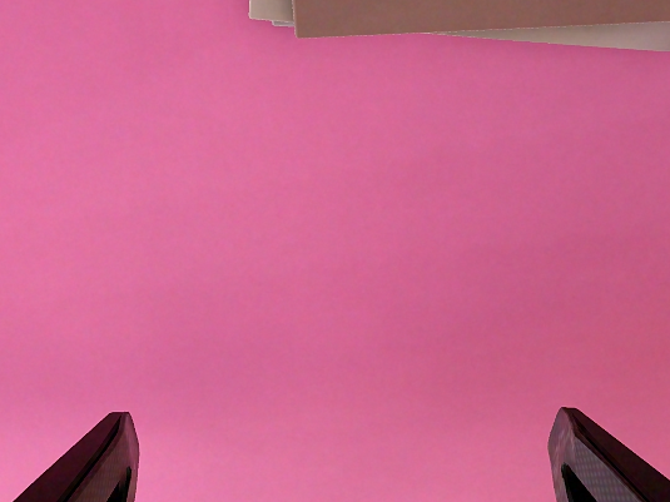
how far is it point <253, 113> to point <371, 85>
Give it in m. -> 0.082
Estimate the camera's range to point <536, 411>. Give it in m. -> 0.731
Which is nearer to us in this shot, point <371, 85> or point <110, 309>? -> point <371, 85>
How much depth separates point <253, 113> from point <500, 264> in m? -> 0.130
Distance of point <586, 318> from the lens in m? -> 0.580
